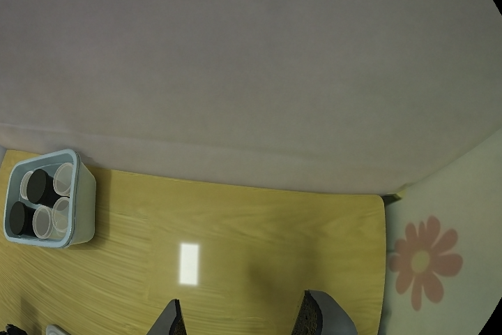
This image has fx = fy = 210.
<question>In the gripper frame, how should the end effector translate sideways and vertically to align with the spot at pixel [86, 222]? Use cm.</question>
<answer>left 23.5 centimetres; down 4.9 centimetres</answer>
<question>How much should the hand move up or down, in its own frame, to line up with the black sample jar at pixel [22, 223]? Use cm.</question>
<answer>down 4.8 centimetres</answer>
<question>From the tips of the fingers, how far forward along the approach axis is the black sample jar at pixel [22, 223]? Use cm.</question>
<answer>9.8 centimetres</answer>
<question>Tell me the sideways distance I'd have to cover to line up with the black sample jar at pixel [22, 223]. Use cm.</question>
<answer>left 36.2 centimetres</answer>
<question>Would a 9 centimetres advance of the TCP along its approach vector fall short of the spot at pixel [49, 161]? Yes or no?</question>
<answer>yes</answer>
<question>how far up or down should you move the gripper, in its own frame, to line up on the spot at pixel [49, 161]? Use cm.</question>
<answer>up 4.2 centimetres</answer>
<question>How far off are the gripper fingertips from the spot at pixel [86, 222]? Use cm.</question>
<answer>28.3 centimetres</answer>
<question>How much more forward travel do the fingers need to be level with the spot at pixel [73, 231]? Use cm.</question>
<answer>10.7 centimetres</answer>
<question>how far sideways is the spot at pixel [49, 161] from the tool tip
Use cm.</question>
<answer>left 33.1 centimetres</answer>
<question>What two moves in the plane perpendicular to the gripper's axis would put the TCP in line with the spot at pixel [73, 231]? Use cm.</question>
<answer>left 22.6 centimetres; down 4.0 centimetres</answer>
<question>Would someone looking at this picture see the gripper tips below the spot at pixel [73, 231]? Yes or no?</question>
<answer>yes</answer>
